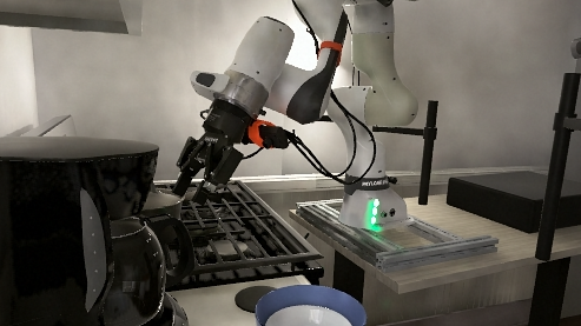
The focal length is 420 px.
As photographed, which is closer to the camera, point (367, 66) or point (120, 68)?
point (367, 66)

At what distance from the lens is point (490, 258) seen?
1117 mm

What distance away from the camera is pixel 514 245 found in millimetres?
1217

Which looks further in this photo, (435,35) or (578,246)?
(435,35)

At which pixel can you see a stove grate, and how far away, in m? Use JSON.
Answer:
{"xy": [197, 271], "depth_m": 0.855}

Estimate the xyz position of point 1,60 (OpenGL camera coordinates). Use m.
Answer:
(-0.726, 0.258, -1.078)

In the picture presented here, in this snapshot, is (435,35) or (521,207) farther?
(435,35)

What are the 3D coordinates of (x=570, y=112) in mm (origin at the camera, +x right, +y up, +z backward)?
(692, 125, -1043)

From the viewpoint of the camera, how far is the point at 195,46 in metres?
1.569

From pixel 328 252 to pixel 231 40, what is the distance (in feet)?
3.288

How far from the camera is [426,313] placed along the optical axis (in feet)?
7.167

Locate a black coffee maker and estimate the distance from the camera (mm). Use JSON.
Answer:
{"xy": [33, 195], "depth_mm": 500}

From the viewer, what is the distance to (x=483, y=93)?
2049 mm

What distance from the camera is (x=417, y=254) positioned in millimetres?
1039

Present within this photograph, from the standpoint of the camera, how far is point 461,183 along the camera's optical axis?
1.547m

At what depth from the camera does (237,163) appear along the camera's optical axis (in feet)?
2.234

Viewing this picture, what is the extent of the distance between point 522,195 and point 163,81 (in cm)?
128.6

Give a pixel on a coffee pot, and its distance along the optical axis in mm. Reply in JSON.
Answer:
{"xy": [133, 293], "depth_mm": 589}

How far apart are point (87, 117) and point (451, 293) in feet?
6.289

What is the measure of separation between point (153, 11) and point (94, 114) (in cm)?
41.9
